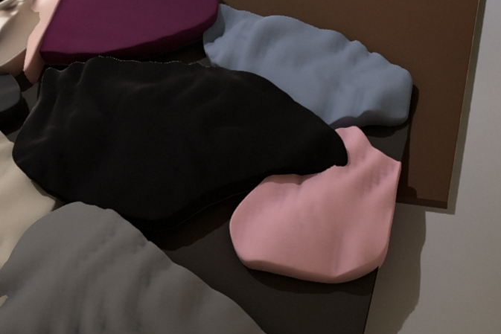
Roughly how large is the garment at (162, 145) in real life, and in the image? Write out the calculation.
Physical size ≈ 36.2 cm
Endpoints: (16, 136), (348, 158)
Apparent size = √((348 − 16)² + (158 − 136)²) = 333 px
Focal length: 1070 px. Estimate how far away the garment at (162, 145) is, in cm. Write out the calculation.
Depth = focal length × physical size ÷ apparent size = 1070 × 36.2 ÷ 333 = 116.3 cm
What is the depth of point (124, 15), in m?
1.272
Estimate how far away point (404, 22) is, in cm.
138.4
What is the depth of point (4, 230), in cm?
108.8
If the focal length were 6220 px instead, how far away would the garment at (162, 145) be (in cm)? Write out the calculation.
Depth = focal length × physical size ÷ apparent size = 6220 × 36.2 ÷ 333 = 676.2 cm
